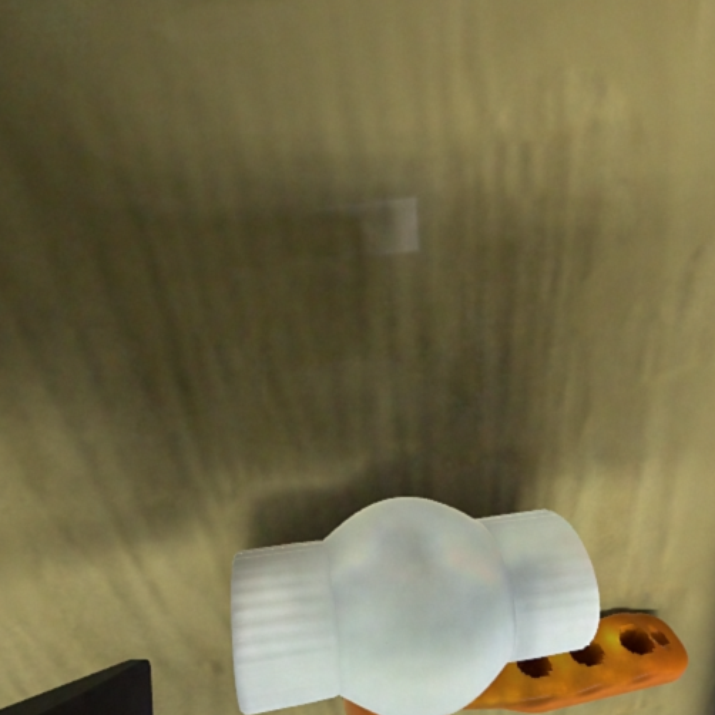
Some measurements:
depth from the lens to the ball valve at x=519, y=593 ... 3.7 inches.
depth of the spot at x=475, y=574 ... 3.5 inches.
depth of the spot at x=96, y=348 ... 3.9 inches.
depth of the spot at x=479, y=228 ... 4.1 inches.
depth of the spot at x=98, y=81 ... 3.4 inches.
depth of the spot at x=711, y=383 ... 4.9 inches.
